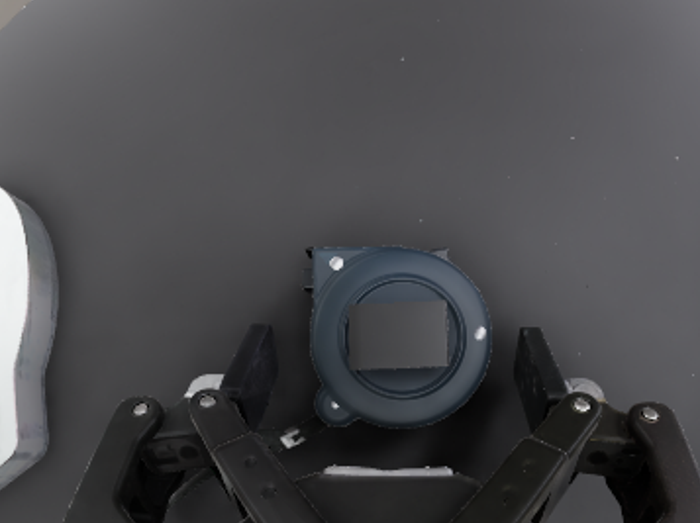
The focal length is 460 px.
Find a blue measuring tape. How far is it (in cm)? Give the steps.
Location: (426, 328)
Opposite edges: (374, 247), (374, 424)
Size in pixels = 424 - 247 = 177 px
True size ≈ 5.8 cm
Depth = focal length * true size / size in pixels = 460 * 5.8 / 177 = 15.1 cm
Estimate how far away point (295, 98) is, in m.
0.22
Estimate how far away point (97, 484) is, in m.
0.08
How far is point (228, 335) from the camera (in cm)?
17.6
